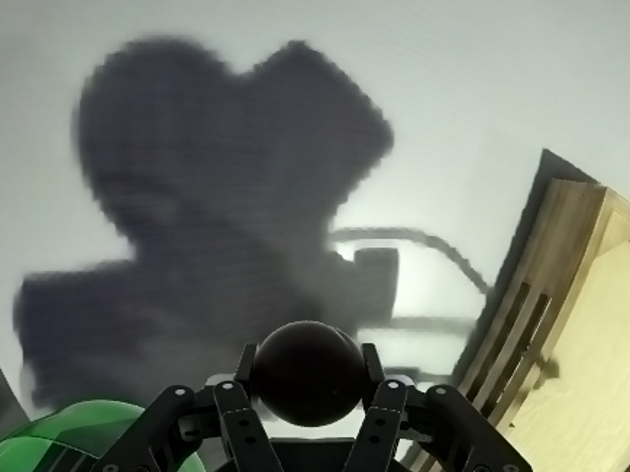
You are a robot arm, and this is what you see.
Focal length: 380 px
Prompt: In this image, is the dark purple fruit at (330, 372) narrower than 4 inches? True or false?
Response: True.

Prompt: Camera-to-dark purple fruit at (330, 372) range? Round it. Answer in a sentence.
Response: The camera is 6 inches from the dark purple fruit at (330, 372).

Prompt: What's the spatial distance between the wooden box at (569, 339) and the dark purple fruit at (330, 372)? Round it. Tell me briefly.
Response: approx 7 inches

